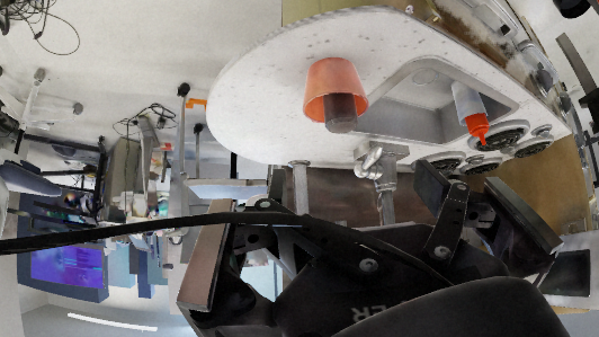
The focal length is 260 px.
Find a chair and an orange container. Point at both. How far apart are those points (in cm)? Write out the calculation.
Chair: at (18, 171), depth ≈ 65.5 cm
Orange container: at (318, 85), depth ≈ 19.9 cm
Offset in the image plane ≈ 132.6 cm
Depth offset = 65.5 − 19.9 = 45.6 cm
Distance = √(offset in the image plane² + depth offset²) = √(132.6² + 45.6²) = 140.2 cm
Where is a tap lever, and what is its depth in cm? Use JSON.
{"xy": [367, 171], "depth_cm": 40.0}
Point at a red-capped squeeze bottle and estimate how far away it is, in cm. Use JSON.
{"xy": [480, 121], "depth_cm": 30.7}
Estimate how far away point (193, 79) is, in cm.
109.7
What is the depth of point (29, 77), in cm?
77.6
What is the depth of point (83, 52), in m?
0.769
